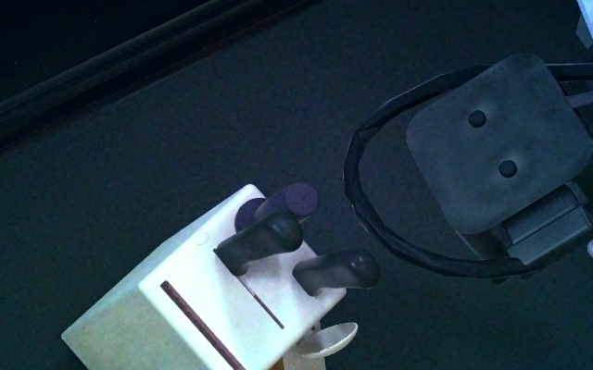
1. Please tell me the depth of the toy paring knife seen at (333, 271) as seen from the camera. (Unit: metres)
0.753 m
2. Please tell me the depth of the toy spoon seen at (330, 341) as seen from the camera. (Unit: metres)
0.828 m
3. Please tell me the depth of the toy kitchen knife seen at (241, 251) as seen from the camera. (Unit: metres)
0.758 m
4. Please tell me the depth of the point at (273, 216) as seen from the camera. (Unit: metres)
0.732 m
